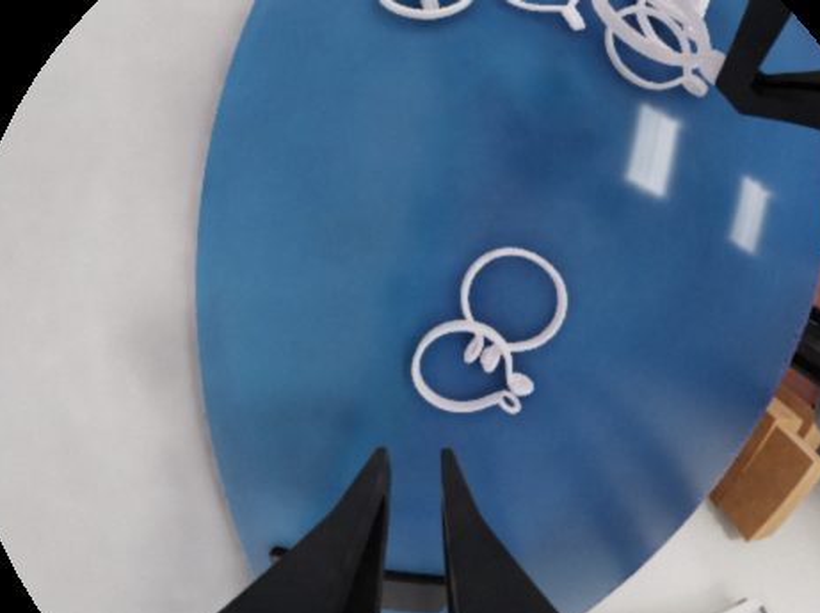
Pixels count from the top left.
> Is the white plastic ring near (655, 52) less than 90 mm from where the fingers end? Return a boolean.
false
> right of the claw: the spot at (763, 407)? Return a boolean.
true
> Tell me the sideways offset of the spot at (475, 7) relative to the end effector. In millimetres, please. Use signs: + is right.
23
